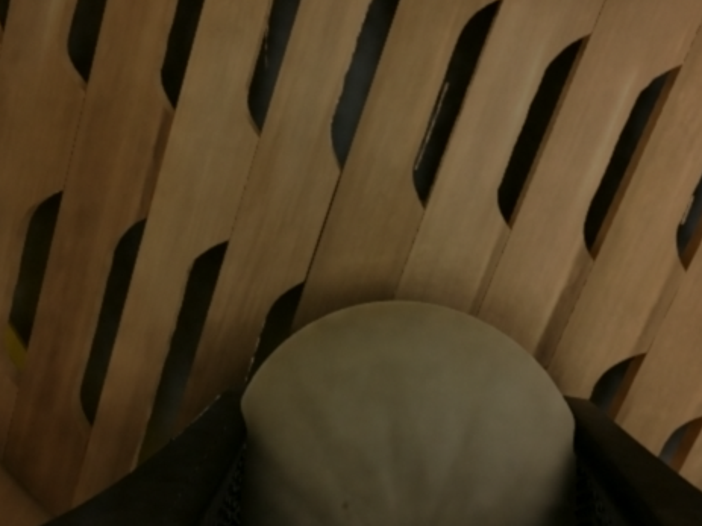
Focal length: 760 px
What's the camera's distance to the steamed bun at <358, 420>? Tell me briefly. From the lens, the steamed bun at <358, 420> is about 9.3 cm away.
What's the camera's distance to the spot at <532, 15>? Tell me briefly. From the lens, the spot at <532, 15> is about 11.0 cm away.
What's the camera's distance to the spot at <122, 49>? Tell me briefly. From the lens, the spot at <122, 49> is about 11.4 cm away.
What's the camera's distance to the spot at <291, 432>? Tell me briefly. From the lens, the spot at <291, 432> is about 9.6 cm away.
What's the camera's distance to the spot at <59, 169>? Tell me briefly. From the lens, the spot at <59, 169> is about 11.9 cm away.
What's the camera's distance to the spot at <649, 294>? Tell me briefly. From the lens, the spot at <649, 294> is about 11.9 cm away.
